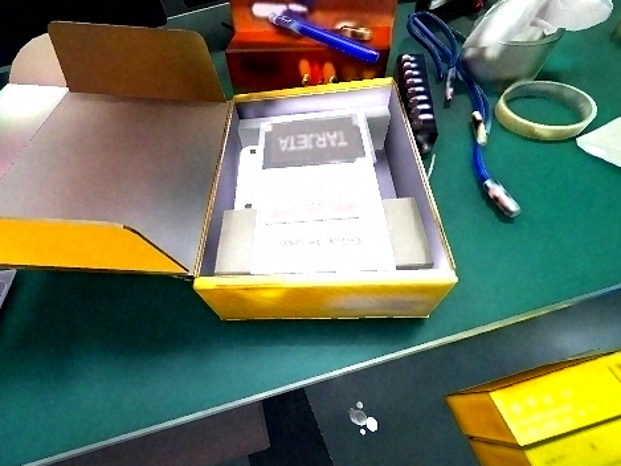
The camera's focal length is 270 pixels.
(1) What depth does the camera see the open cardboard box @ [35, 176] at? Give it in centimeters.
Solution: About 19.2 centimeters.
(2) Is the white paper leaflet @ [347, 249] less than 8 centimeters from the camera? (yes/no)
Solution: No.
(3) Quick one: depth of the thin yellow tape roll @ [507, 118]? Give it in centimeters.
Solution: About 33.5 centimeters.
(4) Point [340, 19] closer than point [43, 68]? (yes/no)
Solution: No.
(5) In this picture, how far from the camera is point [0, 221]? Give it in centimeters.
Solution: About 10.9 centimeters.
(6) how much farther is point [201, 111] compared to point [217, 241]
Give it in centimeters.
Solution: About 5.7 centimeters.
